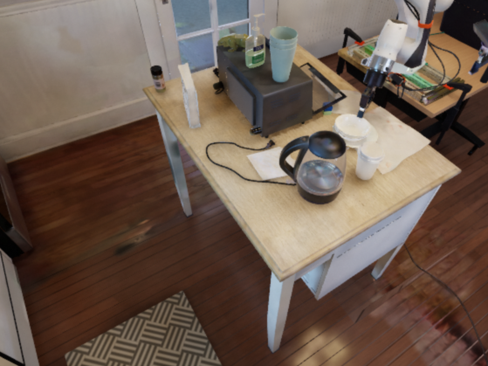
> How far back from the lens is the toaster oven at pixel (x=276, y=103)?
1.24 meters.
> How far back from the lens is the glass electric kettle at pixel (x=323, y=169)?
1.04 meters.
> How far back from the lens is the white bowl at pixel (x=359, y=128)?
1.39 meters.
